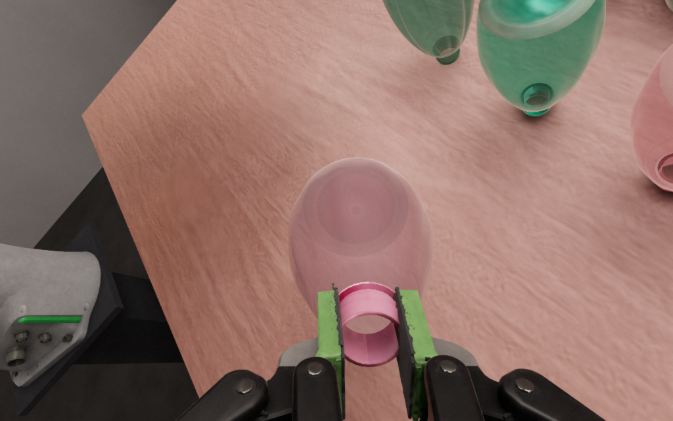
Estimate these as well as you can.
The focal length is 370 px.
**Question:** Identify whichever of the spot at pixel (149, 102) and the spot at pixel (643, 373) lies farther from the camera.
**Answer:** spot at pixel (149, 102)

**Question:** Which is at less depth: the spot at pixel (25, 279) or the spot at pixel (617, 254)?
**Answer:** spot at pixel (617, 254)

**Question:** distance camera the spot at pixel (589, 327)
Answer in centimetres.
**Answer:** 28.2

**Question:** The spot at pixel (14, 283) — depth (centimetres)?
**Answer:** 49.2

